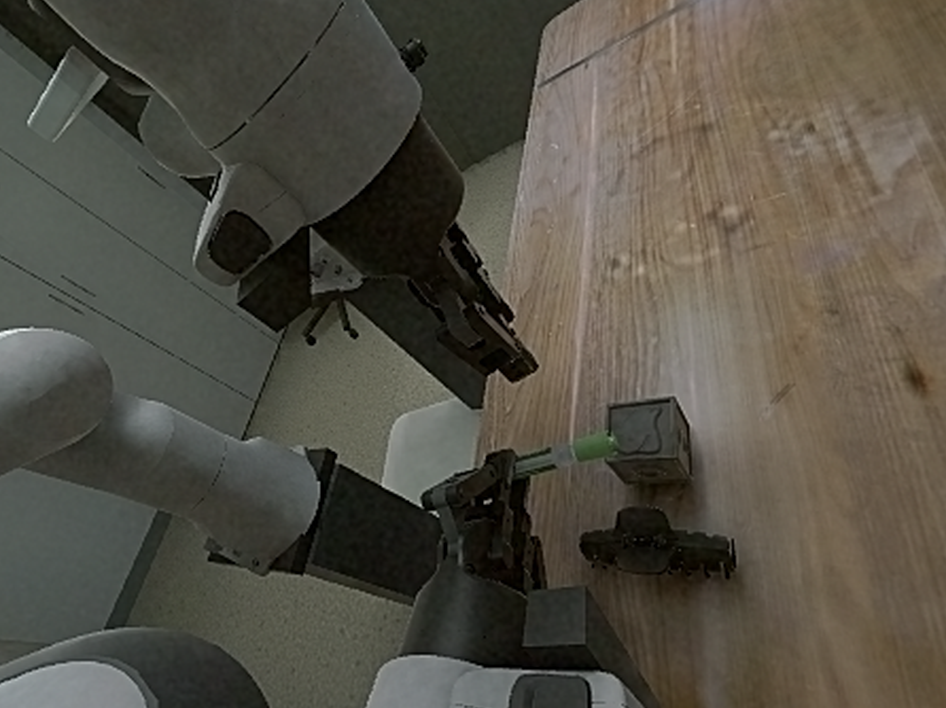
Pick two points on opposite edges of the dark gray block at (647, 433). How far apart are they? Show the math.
True size: about 7.2 cm
Endpoints: (646, 398), (649, 482)
Apparent size = sqrt((649 - 646)^2 + (482 - 398)^2) = 84 px
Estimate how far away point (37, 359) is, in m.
0.371
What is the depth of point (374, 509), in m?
0.717
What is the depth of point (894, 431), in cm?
32.7
